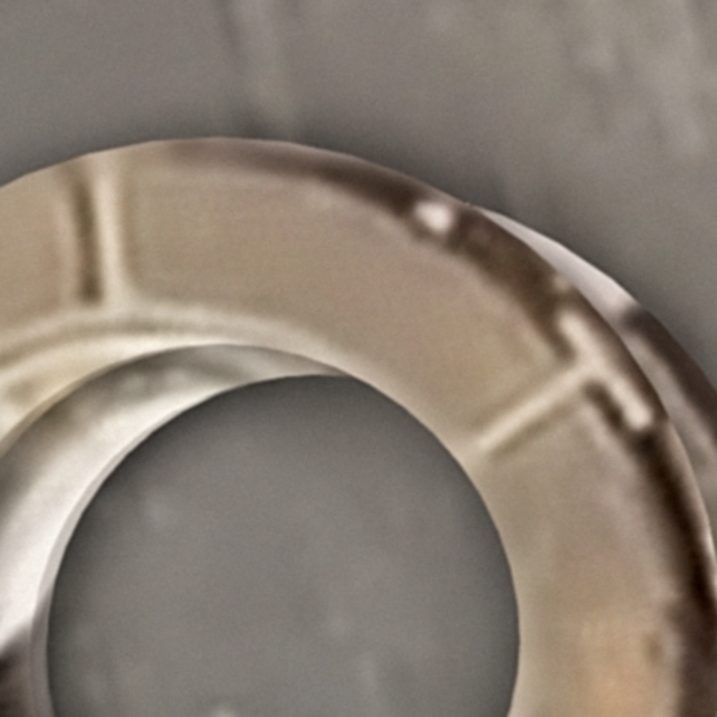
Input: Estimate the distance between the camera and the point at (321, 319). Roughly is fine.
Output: 19 cm.
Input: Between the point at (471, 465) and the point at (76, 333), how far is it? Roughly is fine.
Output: 4 cm.
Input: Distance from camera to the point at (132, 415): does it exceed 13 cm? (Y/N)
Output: Y.
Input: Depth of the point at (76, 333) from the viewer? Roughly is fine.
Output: 19 cm.
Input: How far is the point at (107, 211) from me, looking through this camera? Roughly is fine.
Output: 19 cm.
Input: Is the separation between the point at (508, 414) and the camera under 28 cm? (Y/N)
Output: Y.
